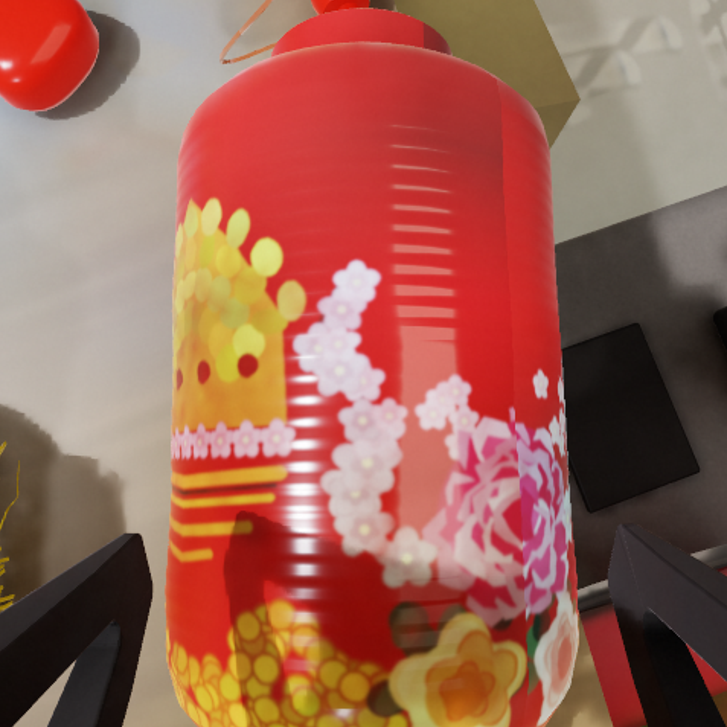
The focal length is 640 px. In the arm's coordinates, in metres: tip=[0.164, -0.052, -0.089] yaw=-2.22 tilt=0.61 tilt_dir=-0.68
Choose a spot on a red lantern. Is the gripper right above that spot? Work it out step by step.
Red lantern: at (406, 569)
Where the gripper would land: (379, 547)
Error right in the picture ≈ 0.006 m
Error up in the picture ≈ -0.004 m
Picture right, in the arm's axes = (cos(yaw), sin(yaw)) = (cos(-2.22), sin(-2.22)) = (-0.605, -0.797)
Picture up, in the arm's axes = (-sin(yaw), cos(yaw)) = (0.797, -0.605)
Move = error right * picture right + error up * picture up = 0.006 * (-0.605, -0.797) + (-0.004) * (0.797, -0.605) = (-0.007, -0.002) m
Target = tip + move = (0.164, -0.052) + (-0.007, -0.002) = (0.157, -0.054) m
Length of the move = sqrt((-0.007)^2 + (-0.002)^2) = 0.007 m
Lined up (within 0.02 m)? 0.007 < 0.02, so yes
